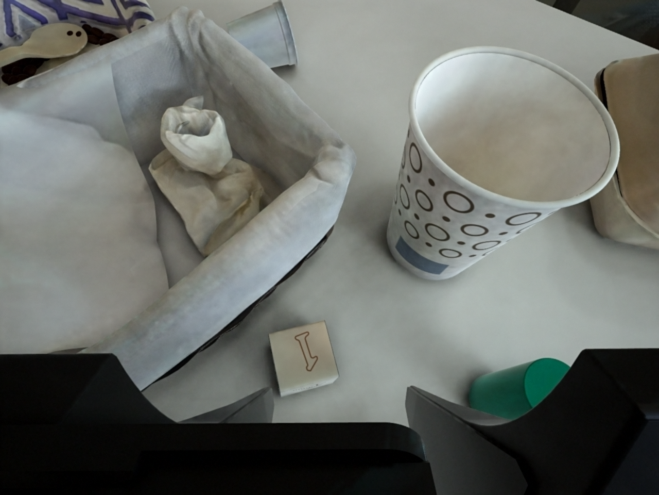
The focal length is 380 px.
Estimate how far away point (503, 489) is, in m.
0.074
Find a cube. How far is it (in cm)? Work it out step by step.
Location: (293, 357)
Edge pixels: (295, 327), (310, 388)
Size in the image = √((310 - 295)² + (388 - 327)²) = 63 px
True size ≈ 3.4 cm
Distance from the camera = focal length × true size / size in the image = 380 × 3.4 / 63 = 20.5 cm
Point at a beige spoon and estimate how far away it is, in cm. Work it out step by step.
Location: (42, 38)
Edge pixels: (4, 49), (86, 35)
Size in the image = √((86 - 4)² + (49 - 35)²) = 83 px
True size ≈ 6.1 cm
Distance from the camera = focal length × true size / size in the image = 380 × 6.1 / 83 = 27.9 cm
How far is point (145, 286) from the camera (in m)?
0.203
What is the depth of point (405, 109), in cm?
31.5
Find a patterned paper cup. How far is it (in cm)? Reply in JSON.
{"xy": [471, 194], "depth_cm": 15.0}
